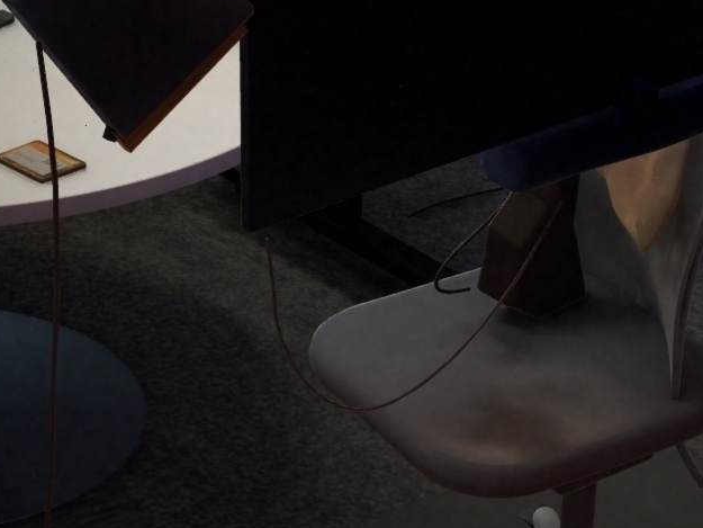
Query: Need depth of pixel 288,97 from the camera. I need it in feet.
Result: 11.5 feet
Query: Depth estimate for pixel 655,225, please. I need it in feet.
Result: 14.1 feet
Query: Depth of pixel 156,59 from the viewer, in feet?
Result: 10.7 feet
Query: Quick sanity check: pixel 655,352 more than 33 feet out from the camera?
Result: no
Query: I want to know how far pixel 156,59 is from pixel 288,97. I need it in feet.
Result: 0.9 feet
Query: How far away does pixel 331,285 sit from the point where this was shot, in feet?
Result: 18.6 feet
Query: What distance separates pixel 592,495 from the camera, in feet?
Result: 14.7 feet
